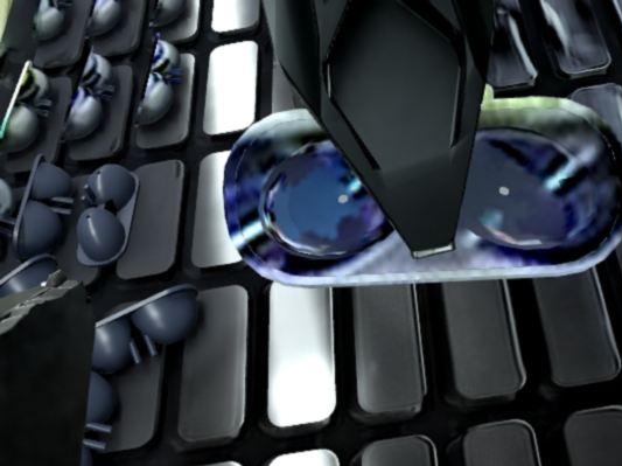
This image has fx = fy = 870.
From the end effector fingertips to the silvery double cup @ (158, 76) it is 0.314 metres.
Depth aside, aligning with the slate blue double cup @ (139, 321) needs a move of 0.083 metres left and 0.124 metres down.
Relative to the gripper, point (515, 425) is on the right.
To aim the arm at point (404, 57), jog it 0.002 metres left and 0.021 metres up.
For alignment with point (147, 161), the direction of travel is left.
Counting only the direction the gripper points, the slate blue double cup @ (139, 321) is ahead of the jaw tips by 0.168 metres.
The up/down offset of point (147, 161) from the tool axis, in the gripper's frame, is 0.110 metres down.
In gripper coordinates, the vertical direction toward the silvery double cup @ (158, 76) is down.
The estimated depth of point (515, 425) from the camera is 0.275 metres.
